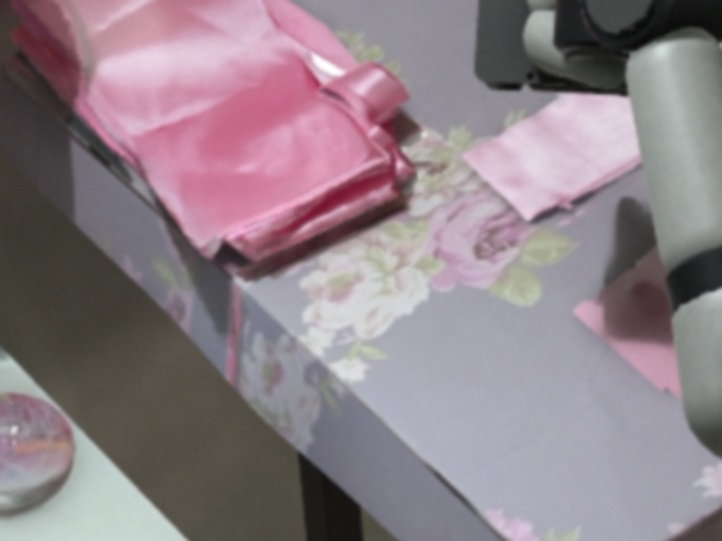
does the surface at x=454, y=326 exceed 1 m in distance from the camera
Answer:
Yes.
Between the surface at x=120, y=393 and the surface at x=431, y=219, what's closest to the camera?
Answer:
surface at x=431, y=219
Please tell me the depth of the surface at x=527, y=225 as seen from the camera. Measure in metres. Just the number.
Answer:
2.67
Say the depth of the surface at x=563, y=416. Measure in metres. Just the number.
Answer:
2.57
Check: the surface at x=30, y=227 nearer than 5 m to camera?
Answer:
Yes.
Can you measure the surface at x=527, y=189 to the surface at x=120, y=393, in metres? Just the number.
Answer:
0.60
